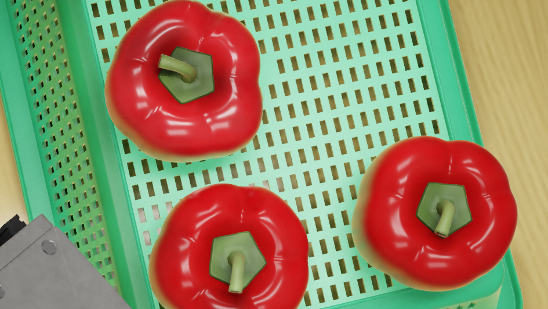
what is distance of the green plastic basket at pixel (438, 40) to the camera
36.0 inches
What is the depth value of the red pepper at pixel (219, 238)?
31.8 inches
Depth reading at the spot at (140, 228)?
34.6 inches
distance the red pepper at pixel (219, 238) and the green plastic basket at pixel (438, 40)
7.1 inches
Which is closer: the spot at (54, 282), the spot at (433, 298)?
the spot at (54, 282)
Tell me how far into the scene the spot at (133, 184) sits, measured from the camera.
34.7 inches
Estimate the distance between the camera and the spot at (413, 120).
35.7 inches
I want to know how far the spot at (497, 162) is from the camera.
32.8 inches
